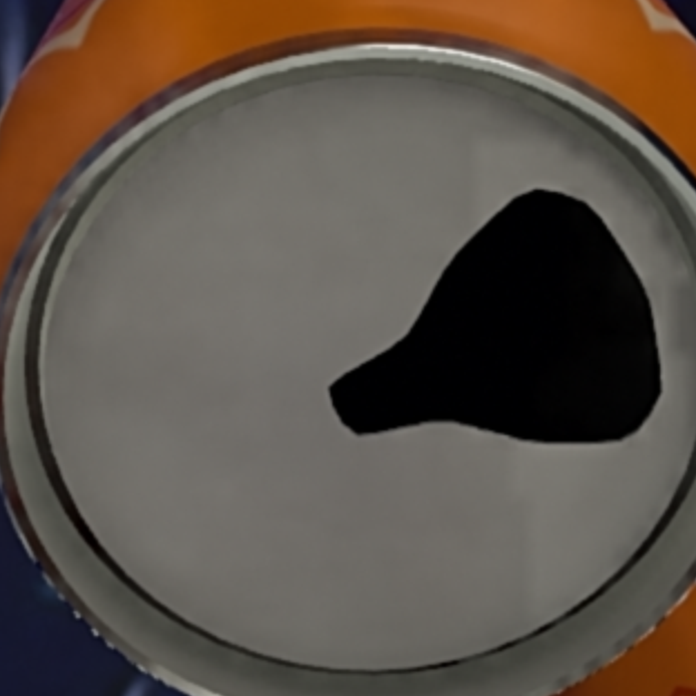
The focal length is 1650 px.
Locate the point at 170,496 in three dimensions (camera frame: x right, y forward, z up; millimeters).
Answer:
(-13, 123, -11)

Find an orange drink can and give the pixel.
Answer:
[402, 233]

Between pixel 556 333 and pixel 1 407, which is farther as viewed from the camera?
pixel 556 333

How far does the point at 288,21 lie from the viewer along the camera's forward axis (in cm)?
11.0

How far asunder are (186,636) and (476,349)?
7.5cm

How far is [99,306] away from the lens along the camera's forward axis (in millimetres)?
116

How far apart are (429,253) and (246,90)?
0.055ft

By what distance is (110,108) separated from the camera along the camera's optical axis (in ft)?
0.37

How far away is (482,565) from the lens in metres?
0.13

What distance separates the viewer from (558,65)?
4.37 inches

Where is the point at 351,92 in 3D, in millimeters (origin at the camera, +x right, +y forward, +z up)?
(0, 110, 17)

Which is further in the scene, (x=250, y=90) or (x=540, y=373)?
(x=540, y=373)

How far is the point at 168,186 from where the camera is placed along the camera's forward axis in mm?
112

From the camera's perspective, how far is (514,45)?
111 millimetres

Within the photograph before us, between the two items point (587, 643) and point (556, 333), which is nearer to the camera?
point (587, 643)

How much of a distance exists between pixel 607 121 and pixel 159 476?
0.04 metres

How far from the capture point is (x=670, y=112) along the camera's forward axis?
0.378 ft
